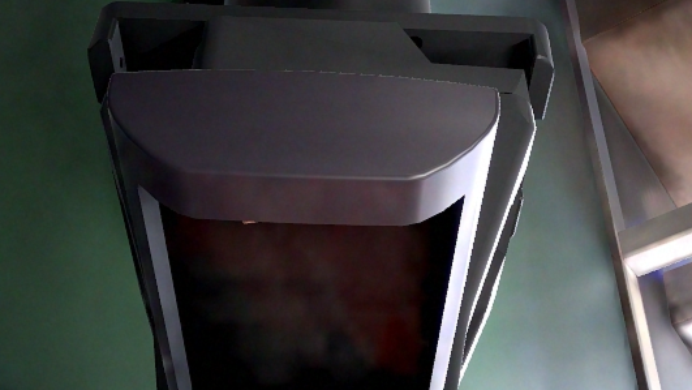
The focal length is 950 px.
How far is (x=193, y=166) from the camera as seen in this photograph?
96mm

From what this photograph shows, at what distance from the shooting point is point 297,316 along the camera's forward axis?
0.441 feet

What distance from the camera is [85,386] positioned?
1.246ft

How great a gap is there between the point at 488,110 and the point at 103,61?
128 millimetres

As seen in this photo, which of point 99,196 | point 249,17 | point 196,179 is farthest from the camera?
point 99,196

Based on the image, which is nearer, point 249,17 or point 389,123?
point 389,123

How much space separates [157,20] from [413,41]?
5.7 centimetres

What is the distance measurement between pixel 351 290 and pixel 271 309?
1.2cm

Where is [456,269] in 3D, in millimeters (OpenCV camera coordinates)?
(14, 9, 116)

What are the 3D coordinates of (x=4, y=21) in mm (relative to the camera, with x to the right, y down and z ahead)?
(-151, -77, 427)

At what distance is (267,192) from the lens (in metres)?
0.10

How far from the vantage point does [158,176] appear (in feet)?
0.32

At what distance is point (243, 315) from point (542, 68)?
0.10 metres

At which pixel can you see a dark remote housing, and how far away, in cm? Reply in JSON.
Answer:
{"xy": [323, 240], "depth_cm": 12.2}

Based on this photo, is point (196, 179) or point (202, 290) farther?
point (202, 290)

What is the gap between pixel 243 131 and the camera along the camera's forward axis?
9.9 centimetres

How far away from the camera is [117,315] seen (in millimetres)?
411

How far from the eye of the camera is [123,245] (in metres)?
0.43
